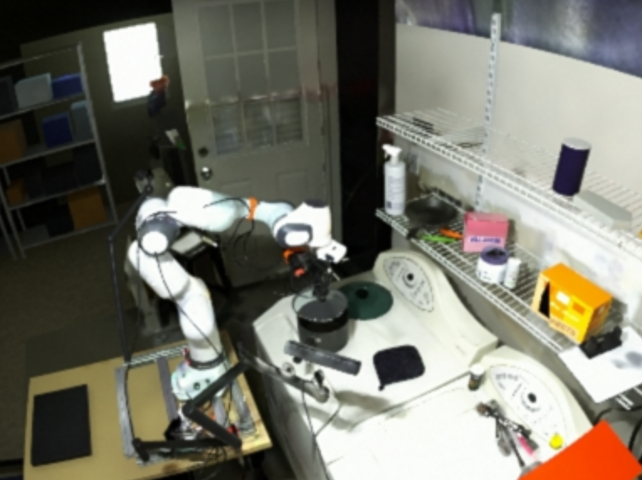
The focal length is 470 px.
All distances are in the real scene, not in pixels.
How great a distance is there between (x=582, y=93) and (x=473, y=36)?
0.50 m

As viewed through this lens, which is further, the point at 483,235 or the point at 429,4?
the point at 429,4

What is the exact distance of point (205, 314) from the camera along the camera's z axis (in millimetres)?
1357

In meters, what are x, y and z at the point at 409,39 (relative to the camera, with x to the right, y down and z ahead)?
(0.377, -0.852, 1.839)

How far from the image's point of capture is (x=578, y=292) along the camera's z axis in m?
1.14

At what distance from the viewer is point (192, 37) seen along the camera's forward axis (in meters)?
2.31

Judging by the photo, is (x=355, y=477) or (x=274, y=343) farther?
(x=274, y=343)

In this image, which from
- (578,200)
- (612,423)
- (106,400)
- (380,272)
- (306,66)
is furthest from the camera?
(306,66)

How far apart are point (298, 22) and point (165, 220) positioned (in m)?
1.74

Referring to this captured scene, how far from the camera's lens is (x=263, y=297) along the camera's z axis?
3.32 m

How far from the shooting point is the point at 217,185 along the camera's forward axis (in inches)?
110.18

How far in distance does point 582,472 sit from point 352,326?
1.03m

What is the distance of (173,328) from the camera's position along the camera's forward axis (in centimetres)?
305.9

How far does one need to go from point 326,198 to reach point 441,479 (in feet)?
7.14

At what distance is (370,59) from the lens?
2806mm

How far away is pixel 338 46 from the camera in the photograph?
2.67m

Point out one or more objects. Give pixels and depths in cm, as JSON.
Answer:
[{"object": "white tall bottle", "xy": [397, 197], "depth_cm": 176.4}, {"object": "orange cardboard box", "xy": [560, 299], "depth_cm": 116.6}, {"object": "black flat rectangle", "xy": [73, 432], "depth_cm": 141.8}]

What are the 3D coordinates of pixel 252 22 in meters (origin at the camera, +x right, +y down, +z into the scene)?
(-0.376, -1.197, 2.366)
